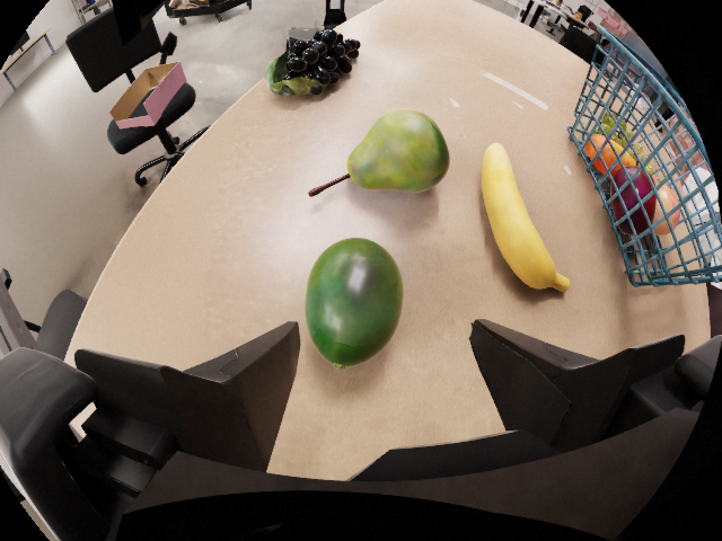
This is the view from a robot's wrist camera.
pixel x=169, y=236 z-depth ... 7.9 inches
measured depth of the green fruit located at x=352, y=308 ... 5.4 inches
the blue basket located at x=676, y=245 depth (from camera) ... 5.9 inches
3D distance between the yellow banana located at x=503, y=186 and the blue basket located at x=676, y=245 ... 7.8 inches
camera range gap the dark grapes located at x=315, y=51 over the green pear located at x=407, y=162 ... 1.7 inches
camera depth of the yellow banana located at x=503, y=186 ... 8.2 inches
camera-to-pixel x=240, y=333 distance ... 7.2 inches
